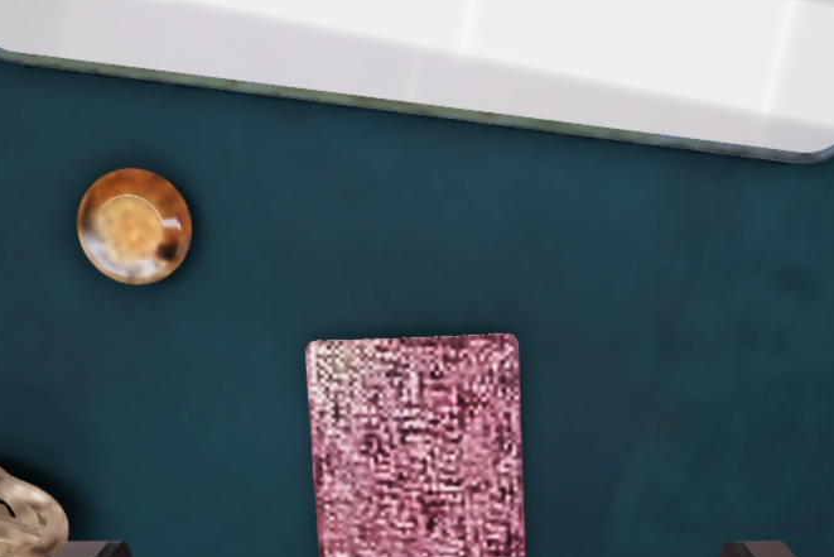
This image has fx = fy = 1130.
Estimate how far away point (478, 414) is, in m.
0.302
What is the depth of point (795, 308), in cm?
29.6
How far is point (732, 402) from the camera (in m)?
0.302
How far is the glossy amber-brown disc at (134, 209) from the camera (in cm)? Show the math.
Physical size ≈ 3.0 cm
Opposite edges: (134, 168), (134, 284)
Apparent size = 284 - 168 = 116 px
Distance = focal length × physical size / apparent size = 1130 × 3.0 / 116 = 29.2 cm
